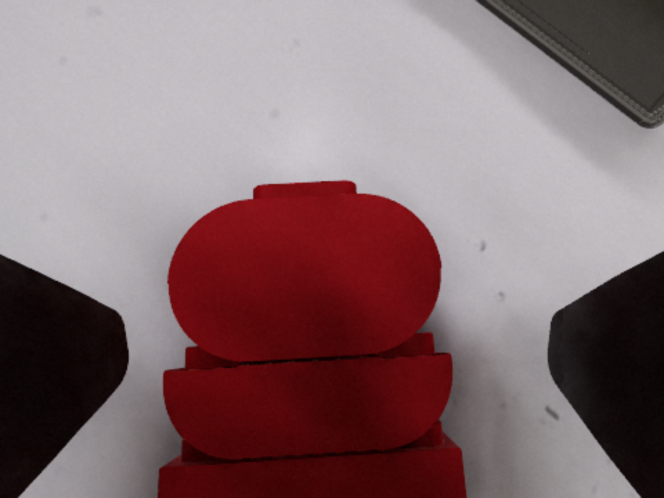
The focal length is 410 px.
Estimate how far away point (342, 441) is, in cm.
8.7
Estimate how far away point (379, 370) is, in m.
0.090
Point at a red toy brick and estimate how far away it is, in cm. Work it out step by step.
Pixel: (209, 412)
Opposite edges: (166, 406), (450, 389)
Apparent size = sqrt((450 - 166)^2 + (406 - 389)^2) = 285 px
True size: about 6.2 cm
Distance from the camera = focal length * true size / apparent size = 410 * 6.2 / 285 = 8.9 cm
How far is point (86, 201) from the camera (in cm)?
13.2
